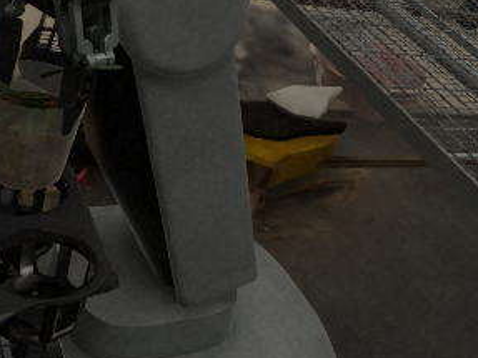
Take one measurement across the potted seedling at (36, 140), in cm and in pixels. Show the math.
Physical size ≈ 10.0 cm
Endpoints: (29, 60), (41, 189)
Size in the image = sqrt((41 - 29)^2 + (189 - 60)^2) = 130 px
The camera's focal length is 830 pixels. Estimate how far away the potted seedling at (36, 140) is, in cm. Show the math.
Depth = focal length * physical size / size in the image = 830 * 10.0 / 130 = 63.8 cm
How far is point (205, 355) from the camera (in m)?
1.127
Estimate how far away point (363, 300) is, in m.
1.782
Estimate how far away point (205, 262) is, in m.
1.068
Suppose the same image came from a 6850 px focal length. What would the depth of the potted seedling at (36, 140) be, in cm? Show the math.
Depth = focal length * physical size / size in the image = 6850 * 10.0 / 130 = 526.9 cm
